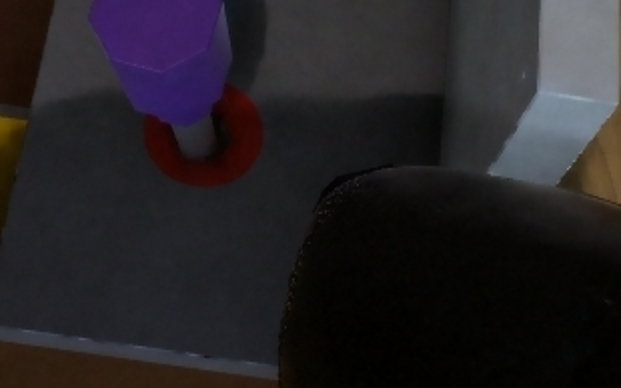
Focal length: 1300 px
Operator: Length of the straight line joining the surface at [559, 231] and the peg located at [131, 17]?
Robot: 3.2in.
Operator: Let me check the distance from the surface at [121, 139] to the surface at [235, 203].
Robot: 0.8in.
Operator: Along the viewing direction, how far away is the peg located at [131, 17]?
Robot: 5.6in.
